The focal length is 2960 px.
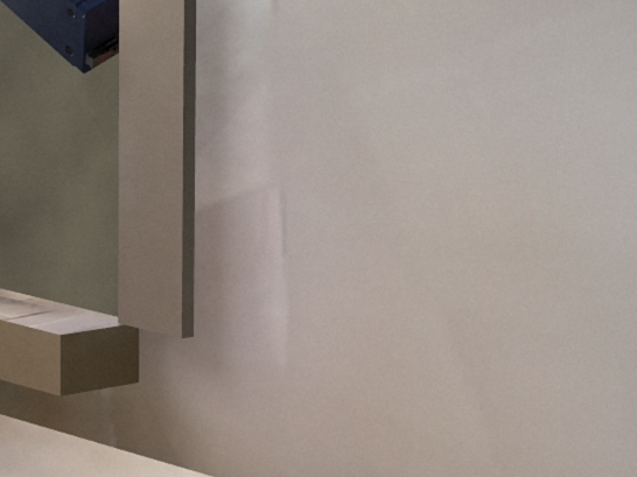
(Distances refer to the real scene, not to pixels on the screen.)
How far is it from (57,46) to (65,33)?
0.049ft

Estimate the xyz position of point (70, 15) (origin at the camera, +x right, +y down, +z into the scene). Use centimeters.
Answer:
(-11.7, -10.5, 139.4)

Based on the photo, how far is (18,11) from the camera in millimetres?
1432

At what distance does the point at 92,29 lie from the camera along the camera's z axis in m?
1.396

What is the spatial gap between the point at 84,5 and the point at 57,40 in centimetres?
3.8

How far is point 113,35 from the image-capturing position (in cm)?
141.3

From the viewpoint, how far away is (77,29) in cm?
139.5

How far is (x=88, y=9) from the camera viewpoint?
1383mm

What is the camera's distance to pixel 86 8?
1383mm

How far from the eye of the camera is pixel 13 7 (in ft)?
4.703

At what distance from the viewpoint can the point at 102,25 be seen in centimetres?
139.9

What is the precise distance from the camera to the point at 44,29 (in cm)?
142.1

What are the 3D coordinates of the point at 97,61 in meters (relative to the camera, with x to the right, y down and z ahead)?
(-0.105, -0.084, 1.407)

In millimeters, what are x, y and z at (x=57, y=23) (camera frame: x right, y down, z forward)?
(-124, -102, 1408)
